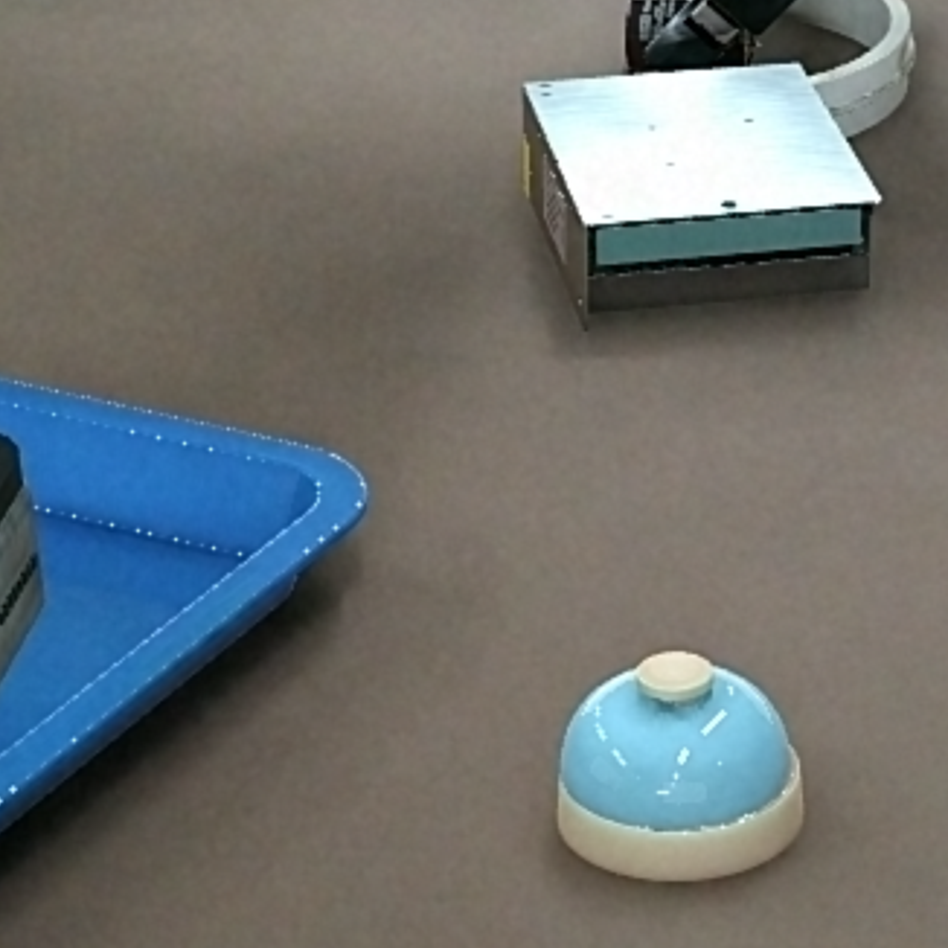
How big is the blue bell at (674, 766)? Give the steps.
Real size ≈ 6.3 cm
Opposite edges: (561, 766), (798, 766)
Size in pixels = 798 - 561 = 237 px
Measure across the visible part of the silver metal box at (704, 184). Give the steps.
Real size ≈ 11.8 cm
Opposite edges: (535, 209), (860, 163)
Size in pixels = √((860 - 535)² + (209 - 163)²) = 328 px
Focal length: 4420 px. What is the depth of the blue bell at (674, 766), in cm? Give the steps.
Distance = focal length × real size / size in pixels = 4420 × 6.3 / 237 = 117.5 cm
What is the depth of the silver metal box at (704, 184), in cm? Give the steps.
Distance = focal length × real size / size in pixels = 4420 × 11.8 / 328 = 159.0 cm
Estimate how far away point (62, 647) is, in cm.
124.8
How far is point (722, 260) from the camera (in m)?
1.477
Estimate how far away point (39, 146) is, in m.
1.602
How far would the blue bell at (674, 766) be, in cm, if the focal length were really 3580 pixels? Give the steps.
Distance = focal length × real size / size in pixels = 3580 × 6.3 / 237 = 95.2 cm
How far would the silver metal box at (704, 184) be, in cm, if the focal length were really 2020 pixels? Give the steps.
Distance = focal length × real size / size in pixels = 2020 × 11.8 / 328 = 72.7 cm
